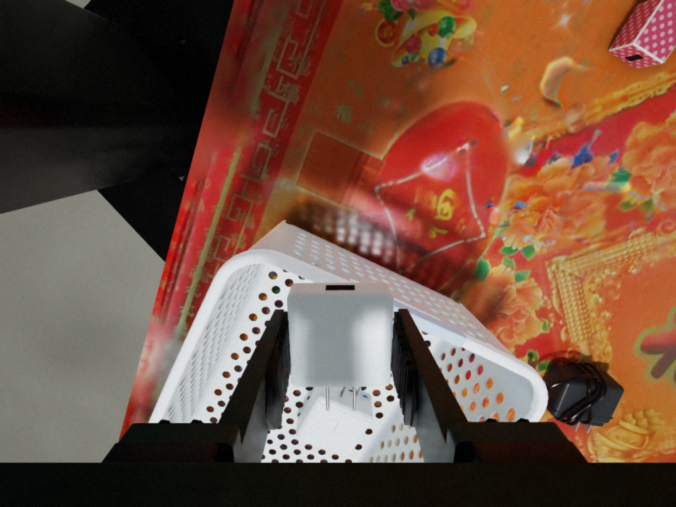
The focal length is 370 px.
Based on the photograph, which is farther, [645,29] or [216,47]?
[216,47]

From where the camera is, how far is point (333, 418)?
331mm

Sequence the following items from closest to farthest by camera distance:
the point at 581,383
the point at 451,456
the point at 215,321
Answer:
1. the point at 451,456
2. the point at 215,321
3. the point at 581,383

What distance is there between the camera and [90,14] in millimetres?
369

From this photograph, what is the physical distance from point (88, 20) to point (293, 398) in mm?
416

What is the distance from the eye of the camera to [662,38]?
245mm

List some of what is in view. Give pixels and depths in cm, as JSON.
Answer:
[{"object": "black charger", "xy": [603, 395], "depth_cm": 32.8}, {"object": "white charger", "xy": [352, 349], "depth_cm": 15.6}]

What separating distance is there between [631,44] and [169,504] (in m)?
0.347

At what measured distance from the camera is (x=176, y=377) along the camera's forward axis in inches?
8.42

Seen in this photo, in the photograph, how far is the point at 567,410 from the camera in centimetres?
33.8

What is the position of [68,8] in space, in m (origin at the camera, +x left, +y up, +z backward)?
(0.245, 0.223, -0.333)

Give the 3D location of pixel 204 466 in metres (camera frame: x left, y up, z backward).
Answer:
(0.027, -0.043, -0.074)

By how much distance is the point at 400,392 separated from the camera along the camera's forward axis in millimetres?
137

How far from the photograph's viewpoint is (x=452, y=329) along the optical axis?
20.5cm

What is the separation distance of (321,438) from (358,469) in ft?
0.970

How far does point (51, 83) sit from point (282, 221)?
7.08 inches

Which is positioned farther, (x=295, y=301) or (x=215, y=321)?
(x=215, y=321)

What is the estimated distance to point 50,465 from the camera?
7.4 cm
